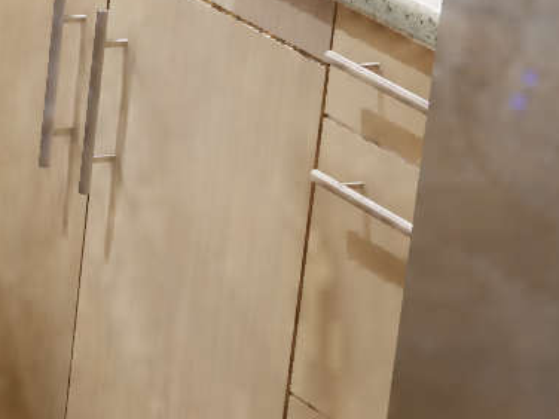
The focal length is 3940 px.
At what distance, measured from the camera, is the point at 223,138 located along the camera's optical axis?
4.07 m

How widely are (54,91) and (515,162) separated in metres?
0.96

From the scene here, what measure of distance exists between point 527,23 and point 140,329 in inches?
37.20

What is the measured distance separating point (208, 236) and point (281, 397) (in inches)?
8.01

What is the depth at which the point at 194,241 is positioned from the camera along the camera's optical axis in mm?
4133

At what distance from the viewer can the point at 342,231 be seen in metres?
3.90

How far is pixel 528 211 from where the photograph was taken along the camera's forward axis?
3436 millimetres

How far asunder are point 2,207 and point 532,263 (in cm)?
117.1

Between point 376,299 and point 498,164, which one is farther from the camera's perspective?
point 376,299

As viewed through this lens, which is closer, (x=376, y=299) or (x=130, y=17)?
(x=376, y=299)

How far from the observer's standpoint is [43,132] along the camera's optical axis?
4307 millimetres

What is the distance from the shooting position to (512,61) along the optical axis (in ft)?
11.28

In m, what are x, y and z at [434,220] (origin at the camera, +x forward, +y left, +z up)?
(3.554, -0.140, -0.010)

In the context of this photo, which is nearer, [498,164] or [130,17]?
[498,164]

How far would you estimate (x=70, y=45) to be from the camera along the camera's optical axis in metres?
4.32

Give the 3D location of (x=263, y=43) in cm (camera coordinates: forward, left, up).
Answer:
(399.2, 1.6, 16.8)

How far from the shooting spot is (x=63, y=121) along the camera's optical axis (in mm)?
4344

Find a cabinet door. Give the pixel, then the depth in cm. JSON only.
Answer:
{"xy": [211, 281], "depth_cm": 410.9}
